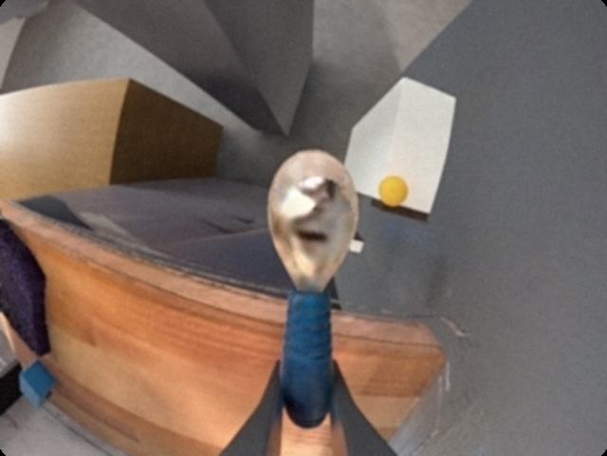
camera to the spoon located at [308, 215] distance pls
9.7 centimeters.

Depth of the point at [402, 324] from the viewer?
13.4 centimeters.

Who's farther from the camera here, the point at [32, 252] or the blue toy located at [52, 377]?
The blue toy located at [52, 377].

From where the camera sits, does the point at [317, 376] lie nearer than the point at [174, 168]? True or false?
True.

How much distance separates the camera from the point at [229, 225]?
27.5 centimeters.

